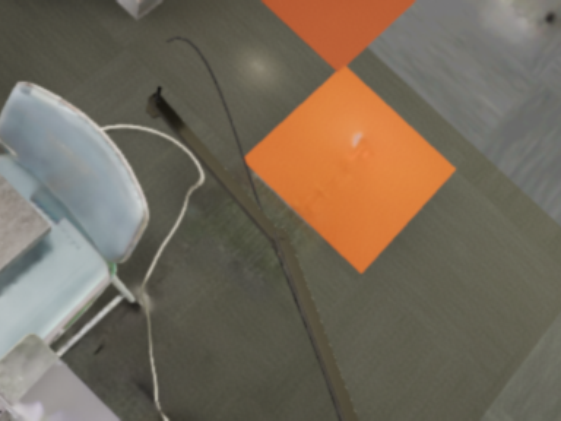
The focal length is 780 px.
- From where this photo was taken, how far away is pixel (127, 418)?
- approximately 2.52 m
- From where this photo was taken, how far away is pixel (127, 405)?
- approximately 2.53 m
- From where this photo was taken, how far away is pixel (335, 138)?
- approximately 3.03 m
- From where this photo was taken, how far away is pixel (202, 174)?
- approximately 2.84 m
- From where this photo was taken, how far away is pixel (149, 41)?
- approximately 2.97 m
